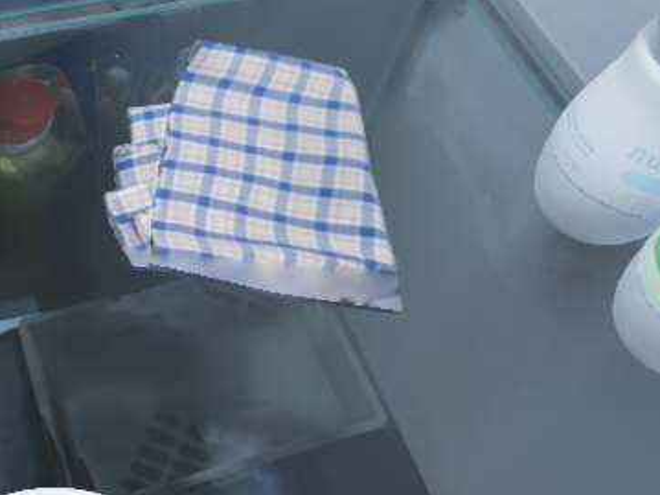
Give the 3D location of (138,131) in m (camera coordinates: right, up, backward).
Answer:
(-0.080, 0.049, -0.335)

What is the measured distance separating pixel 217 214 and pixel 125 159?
46 mm

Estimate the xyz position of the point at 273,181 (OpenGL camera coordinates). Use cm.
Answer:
(-2.5, 2.6, -33.1)

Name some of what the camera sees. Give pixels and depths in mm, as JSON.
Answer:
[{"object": "blue checked cloth", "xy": [254, 186], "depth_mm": 327}]

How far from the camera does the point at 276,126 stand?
1.135ft

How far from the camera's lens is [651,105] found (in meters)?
0.302

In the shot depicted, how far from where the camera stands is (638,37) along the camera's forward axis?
30.7 centimetres

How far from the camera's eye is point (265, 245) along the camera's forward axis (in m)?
0.314

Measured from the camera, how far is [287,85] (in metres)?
0.355

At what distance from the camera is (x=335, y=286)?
31.2cm

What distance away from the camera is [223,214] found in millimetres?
316

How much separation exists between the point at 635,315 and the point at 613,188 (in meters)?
0.044

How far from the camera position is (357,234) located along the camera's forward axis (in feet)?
1.068

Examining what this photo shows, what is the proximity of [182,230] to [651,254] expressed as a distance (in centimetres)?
15.6
